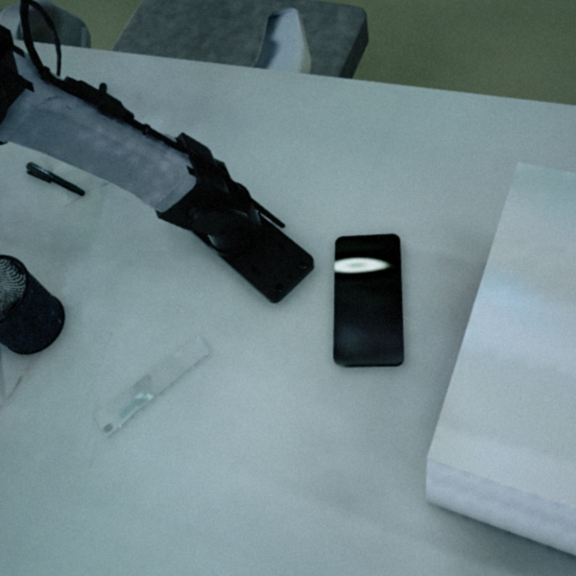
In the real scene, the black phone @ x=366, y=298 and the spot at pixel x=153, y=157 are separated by 0.27 meters, point to point.
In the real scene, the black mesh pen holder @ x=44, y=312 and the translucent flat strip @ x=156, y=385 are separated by 0.15 meters, point to point.
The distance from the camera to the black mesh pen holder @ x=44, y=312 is 0.76 meters.
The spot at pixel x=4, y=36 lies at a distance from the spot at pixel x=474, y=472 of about 0.47 meters.
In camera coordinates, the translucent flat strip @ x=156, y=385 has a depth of 0.75 meters.
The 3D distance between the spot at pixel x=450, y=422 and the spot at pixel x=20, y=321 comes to 0.48 meters.
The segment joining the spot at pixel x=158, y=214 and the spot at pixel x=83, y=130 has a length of 0.13 meters.
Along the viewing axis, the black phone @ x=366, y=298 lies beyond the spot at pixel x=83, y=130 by 0.18 meters.
